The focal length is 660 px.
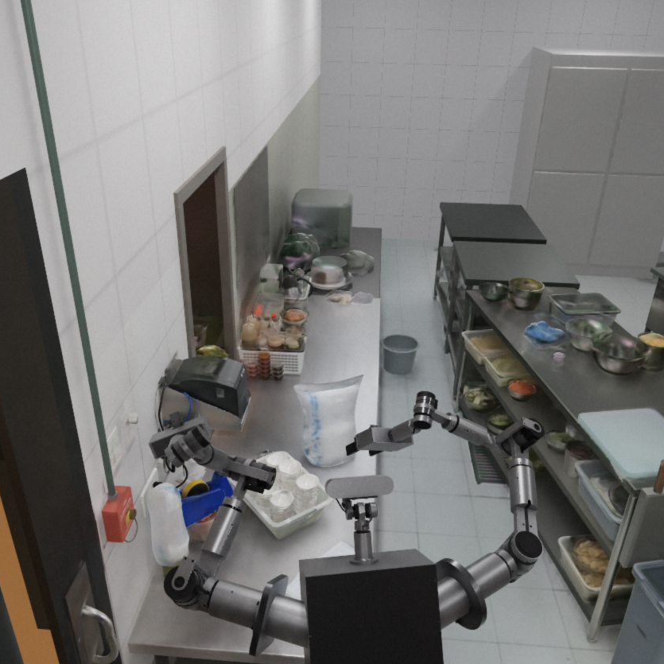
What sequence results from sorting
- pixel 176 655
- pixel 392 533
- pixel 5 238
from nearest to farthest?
pixel 5 238 → pixel 176 655 → pixel 392 533

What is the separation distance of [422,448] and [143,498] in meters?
2.364

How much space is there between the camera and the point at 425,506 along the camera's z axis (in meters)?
3.424

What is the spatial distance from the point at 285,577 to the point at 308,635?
0.554 feet

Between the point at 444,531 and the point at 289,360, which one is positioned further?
the point at 444,531

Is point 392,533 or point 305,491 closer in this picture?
point 305,491

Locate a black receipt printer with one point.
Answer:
[198, 374]

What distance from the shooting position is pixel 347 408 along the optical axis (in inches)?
90.52

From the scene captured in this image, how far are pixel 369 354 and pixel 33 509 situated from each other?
6.840ft

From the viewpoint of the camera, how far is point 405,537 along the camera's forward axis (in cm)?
322.5

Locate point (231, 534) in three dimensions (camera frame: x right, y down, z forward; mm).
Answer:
(-249, 501, 1609)

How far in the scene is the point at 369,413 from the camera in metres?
2.681

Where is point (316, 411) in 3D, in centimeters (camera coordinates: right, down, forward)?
(-5.5, 27.6, 226.5)

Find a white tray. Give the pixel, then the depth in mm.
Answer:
[281,530], 1999 mm

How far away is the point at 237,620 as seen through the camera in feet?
4.733

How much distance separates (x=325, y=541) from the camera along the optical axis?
204.4 cm

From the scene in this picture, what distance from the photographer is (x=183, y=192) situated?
6.467ft

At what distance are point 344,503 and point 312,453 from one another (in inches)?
33.40

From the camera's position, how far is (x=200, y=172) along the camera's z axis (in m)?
2.159
